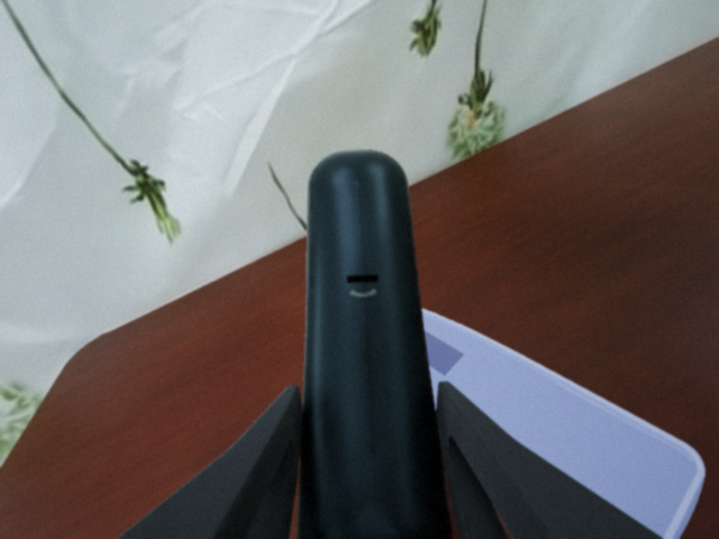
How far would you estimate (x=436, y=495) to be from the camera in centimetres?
9.2

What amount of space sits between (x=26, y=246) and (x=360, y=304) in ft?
1.221

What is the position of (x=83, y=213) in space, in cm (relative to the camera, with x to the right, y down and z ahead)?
(-25.3, -5.1, 31.6)

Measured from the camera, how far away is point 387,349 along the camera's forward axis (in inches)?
4.26

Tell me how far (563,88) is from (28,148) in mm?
527

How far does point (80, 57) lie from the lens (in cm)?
24.9

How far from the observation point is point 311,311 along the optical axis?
11.8cm

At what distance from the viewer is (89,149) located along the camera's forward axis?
0.935ft

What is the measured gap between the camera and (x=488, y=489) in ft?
0.220

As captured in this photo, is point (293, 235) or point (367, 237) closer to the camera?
point (367, 237)

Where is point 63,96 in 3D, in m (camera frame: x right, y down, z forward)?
(-0.220, -0.129, 0.256)

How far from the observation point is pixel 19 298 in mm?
335

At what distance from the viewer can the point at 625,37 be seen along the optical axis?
15.01 inches

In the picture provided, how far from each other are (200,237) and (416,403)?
324mm

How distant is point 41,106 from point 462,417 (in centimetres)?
35.0

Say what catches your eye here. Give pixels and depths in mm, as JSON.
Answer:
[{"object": "black remote control", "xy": [365, 462], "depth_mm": 93}]

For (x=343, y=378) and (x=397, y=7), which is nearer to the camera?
(x=343, y=378)

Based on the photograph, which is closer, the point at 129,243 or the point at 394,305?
the point at 394,305
